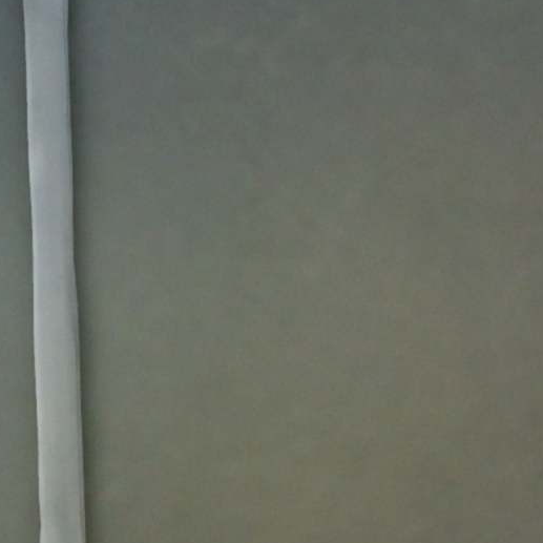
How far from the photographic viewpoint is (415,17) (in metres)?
0.308

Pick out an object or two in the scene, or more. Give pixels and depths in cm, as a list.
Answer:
- wrapped stirrer [47,205]: 28.8 cm

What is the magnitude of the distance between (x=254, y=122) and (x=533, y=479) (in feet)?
0.341

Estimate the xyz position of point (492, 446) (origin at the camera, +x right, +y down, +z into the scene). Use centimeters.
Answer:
(5.1, 4.0, 30.5)

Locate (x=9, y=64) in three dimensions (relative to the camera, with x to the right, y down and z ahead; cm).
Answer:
(-5.7, -4.5, 29.1)

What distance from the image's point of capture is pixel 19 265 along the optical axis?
289mm

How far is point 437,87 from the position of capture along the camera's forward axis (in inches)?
12.12

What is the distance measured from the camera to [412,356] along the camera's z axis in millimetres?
303

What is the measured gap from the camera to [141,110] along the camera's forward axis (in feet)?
0.969

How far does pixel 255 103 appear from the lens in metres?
0.300

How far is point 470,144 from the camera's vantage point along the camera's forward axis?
1.012ft

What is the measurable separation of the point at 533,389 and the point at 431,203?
4.9cm

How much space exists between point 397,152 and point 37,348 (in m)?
0.093

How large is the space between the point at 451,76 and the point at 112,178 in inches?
3.21

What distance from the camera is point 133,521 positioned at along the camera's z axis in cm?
29.0
